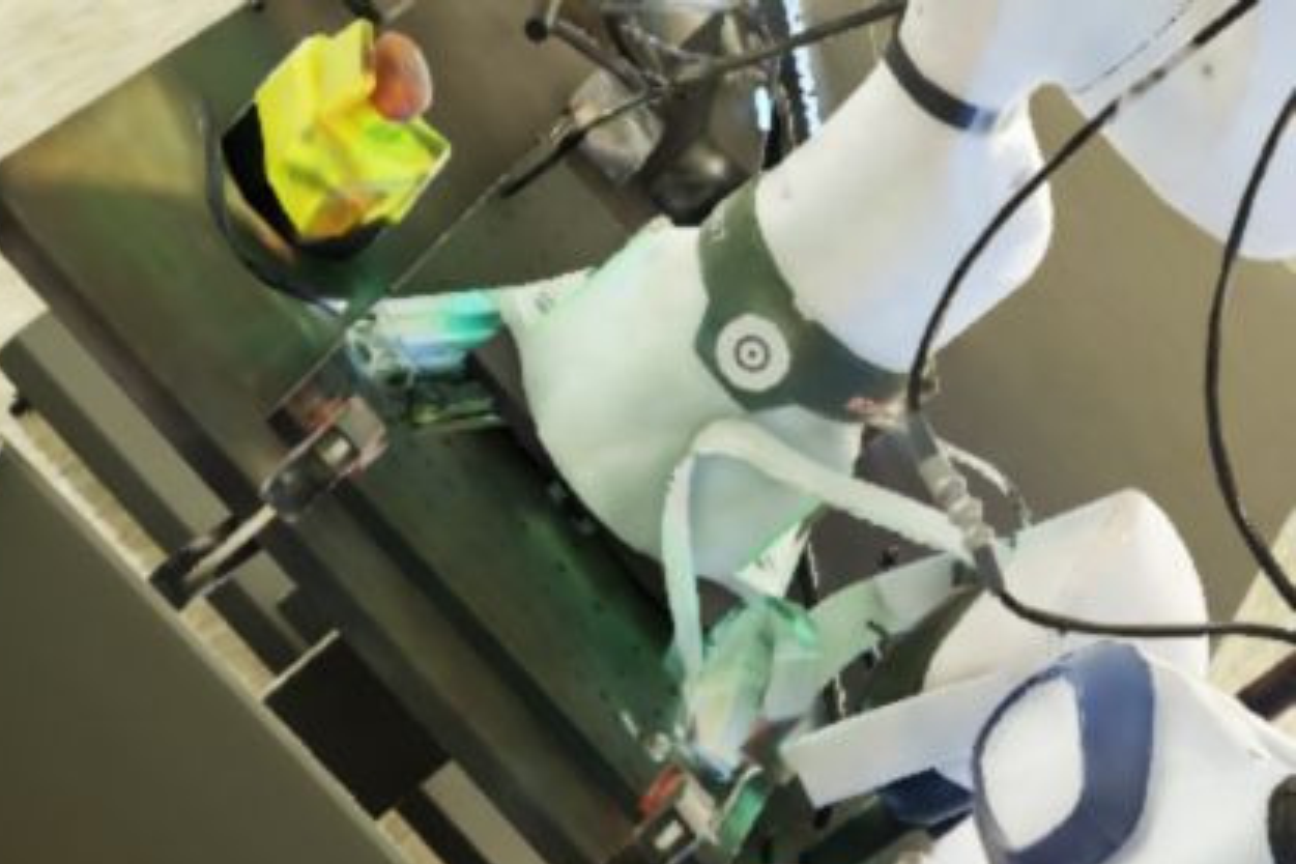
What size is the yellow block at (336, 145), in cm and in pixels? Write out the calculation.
Real size ≈ 10.4 cm
Endpoints: (262, 220), (423, 59)
Apparent size = sqrt((423 - 262)^2 + (220 - 59)^2) = 228 px
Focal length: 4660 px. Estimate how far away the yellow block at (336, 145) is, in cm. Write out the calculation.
Distance from the camera = focal length * real size / apparent size = 4660 * 10.4 / 228 = 212.6 cm
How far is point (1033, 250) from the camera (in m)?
2.06
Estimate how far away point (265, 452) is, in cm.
206.2
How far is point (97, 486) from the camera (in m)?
3.34
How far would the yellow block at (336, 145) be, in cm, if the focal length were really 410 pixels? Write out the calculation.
Distance from the camera = focal length * real size / apparent size = 410 * 10.4 / 228 = 18.7 cm
